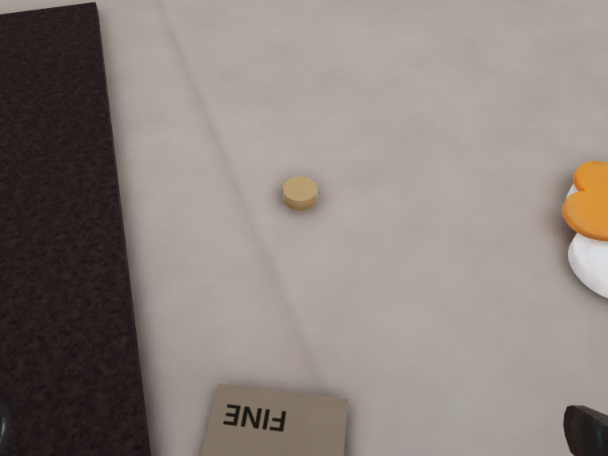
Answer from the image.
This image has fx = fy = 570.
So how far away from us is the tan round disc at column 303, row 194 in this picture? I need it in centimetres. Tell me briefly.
Approximately 32.2 centimetres.
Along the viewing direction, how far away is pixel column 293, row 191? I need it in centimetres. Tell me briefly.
About 32.4 centimetres from the camera.
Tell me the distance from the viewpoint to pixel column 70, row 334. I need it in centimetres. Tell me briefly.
26.3 centimetres or so.
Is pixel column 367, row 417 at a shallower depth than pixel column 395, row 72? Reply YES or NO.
YES
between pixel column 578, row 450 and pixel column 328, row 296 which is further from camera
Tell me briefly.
Pixel column 328, row 296.
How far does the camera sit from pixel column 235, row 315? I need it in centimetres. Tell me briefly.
It's about 28.0 centimetres away.
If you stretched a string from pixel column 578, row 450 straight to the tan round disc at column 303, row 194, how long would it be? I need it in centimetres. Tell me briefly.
23.7 centimetres
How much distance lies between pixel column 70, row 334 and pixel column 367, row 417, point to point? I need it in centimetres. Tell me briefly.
Straight line: 14.1 centimetres.
